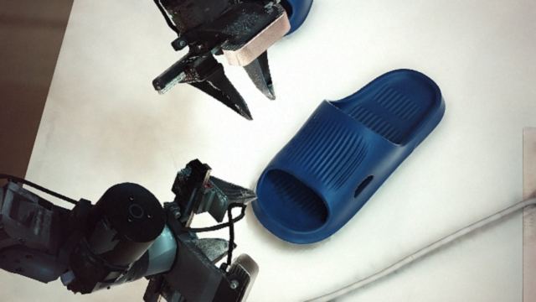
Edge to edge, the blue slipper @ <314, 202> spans 0.4 ft.
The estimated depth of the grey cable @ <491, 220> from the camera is 5.1 ft.
